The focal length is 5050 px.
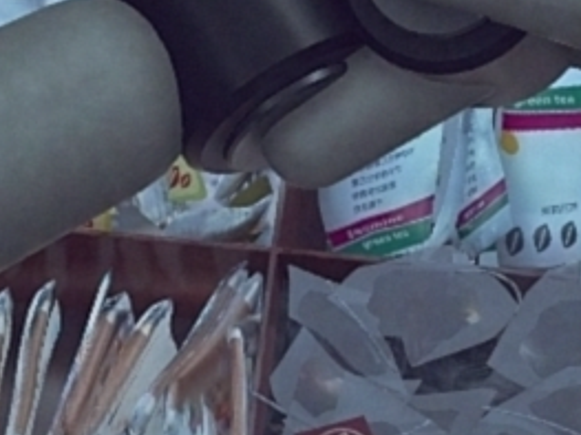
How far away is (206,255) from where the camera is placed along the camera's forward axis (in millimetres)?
1529

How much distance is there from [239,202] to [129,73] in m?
0.271

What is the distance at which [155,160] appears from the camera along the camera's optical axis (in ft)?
4.223

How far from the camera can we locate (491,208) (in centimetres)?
153.3

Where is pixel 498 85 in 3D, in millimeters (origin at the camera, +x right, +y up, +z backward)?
(53, 34, -1286)

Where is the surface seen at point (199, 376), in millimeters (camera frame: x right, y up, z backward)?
(-27, -48, -1509)

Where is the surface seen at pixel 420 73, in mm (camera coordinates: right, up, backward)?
(33, 36, -1271)

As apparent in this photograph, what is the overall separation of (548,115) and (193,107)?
0.286 metres

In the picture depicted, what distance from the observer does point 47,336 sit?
60.86 inches

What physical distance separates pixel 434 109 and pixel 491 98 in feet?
0.068

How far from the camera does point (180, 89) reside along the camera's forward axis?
1.285m

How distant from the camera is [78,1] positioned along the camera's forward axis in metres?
1.291

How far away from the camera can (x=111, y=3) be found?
1291mm

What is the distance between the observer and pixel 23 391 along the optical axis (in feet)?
4.988

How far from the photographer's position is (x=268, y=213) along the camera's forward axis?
154.0 cm
